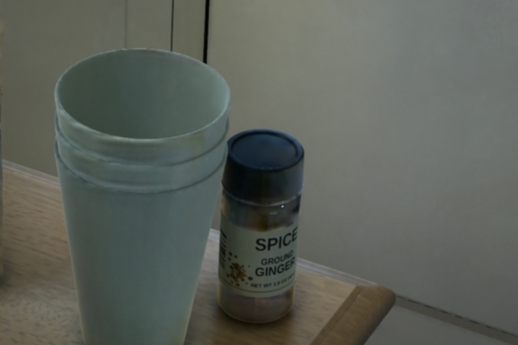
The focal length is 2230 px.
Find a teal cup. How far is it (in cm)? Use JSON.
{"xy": [122, 116], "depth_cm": 119.8}
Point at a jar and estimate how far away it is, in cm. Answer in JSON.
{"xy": [274, 183], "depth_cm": 120.3}
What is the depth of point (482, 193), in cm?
231.1
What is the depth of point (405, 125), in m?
2.311
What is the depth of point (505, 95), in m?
2.240
